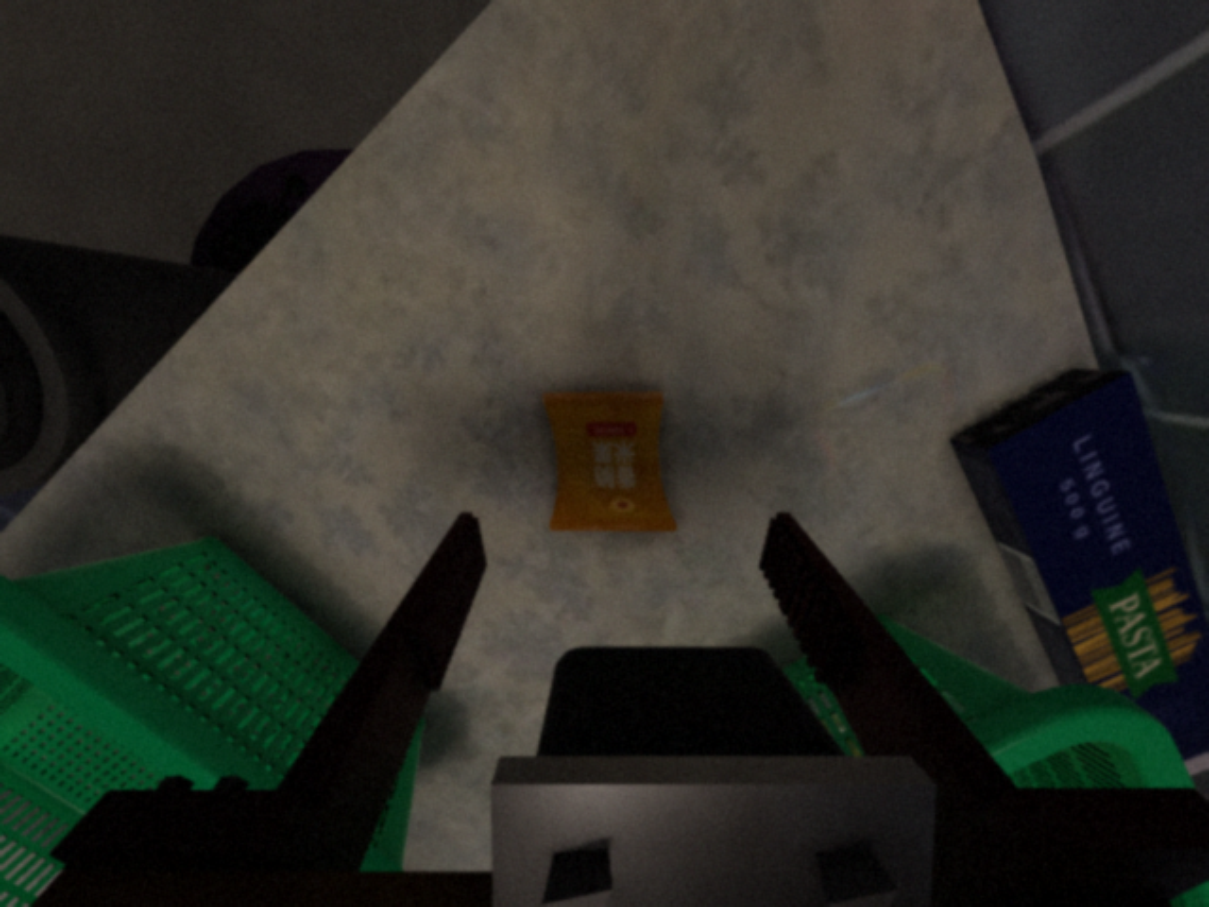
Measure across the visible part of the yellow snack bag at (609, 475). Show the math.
True size ≈ 7.9 cm
Edges: (605, 391), (613, 530)
Apparent size = √((613 - 605)² + (530 - 391)²) = 139 px
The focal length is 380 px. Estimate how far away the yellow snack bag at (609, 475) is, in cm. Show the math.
Distance = focal length · true size / apparent size = 380 · 7.9 / 139 = 21.6 cm
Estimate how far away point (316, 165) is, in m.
0.54
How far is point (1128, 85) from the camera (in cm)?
15.3
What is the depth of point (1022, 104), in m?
0.19
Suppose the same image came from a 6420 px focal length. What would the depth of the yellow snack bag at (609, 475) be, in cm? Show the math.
Distance = focal length · true size / apparent size = 6420 · 7.9 / 139 = 364.9 cm
